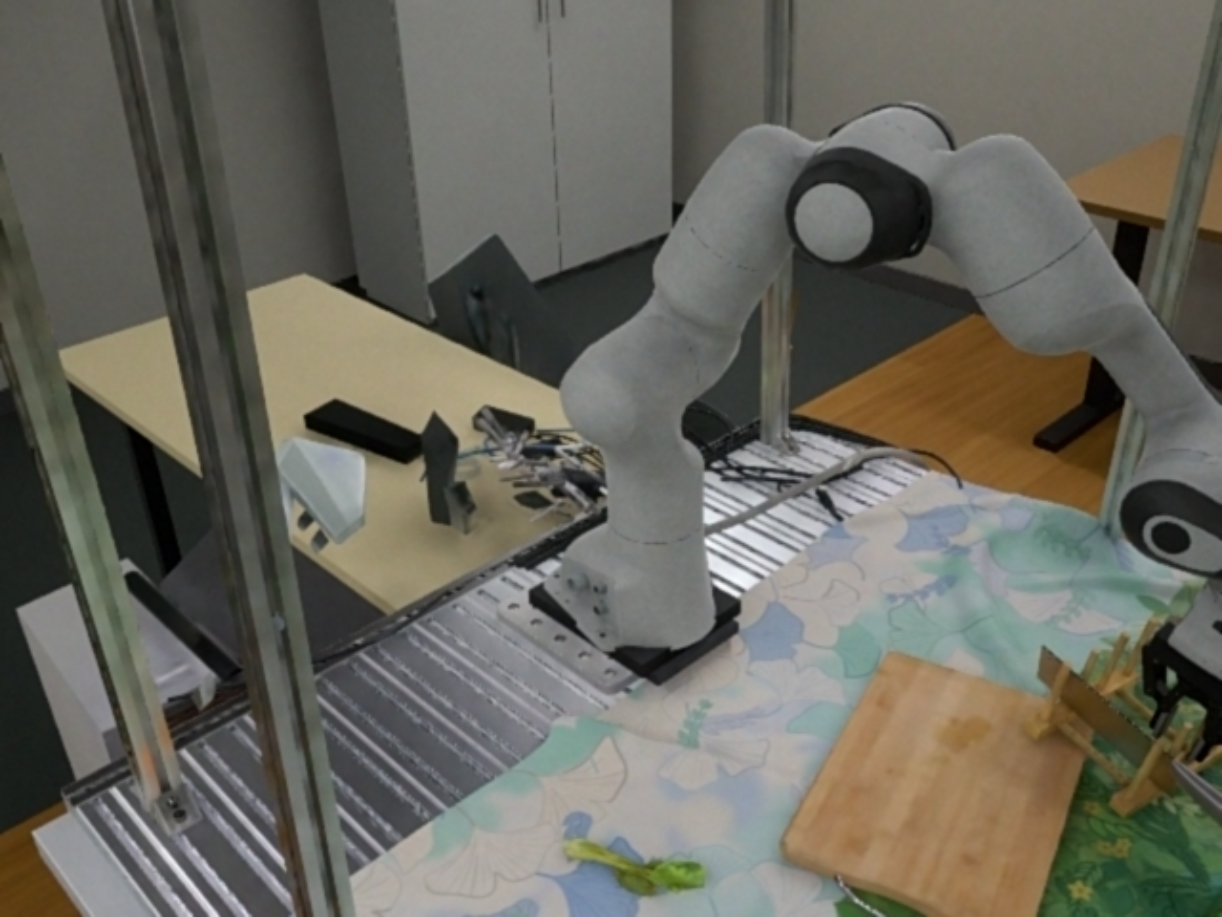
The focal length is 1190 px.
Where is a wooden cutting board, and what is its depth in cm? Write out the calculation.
Pixel: (957, 757)
Edges: (823, 763), (1059, 838)
Apparent size = √((1059 - 823)² + (838 - 763)²) = 248 px
Real size ≈ 23.9 cm
Depth = focal length × real size / apparent size = 1190 × 23.9 / 248 = 114.7 cm
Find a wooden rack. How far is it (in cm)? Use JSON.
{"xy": [1125, 801], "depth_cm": 119.9}
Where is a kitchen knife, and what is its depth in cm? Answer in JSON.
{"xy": [1133, 753], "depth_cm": 121.6}
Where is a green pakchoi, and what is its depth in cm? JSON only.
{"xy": [648, 881], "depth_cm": 114.3}
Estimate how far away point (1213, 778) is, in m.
1.25
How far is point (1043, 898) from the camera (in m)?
1.12
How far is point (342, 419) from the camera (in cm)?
199.4
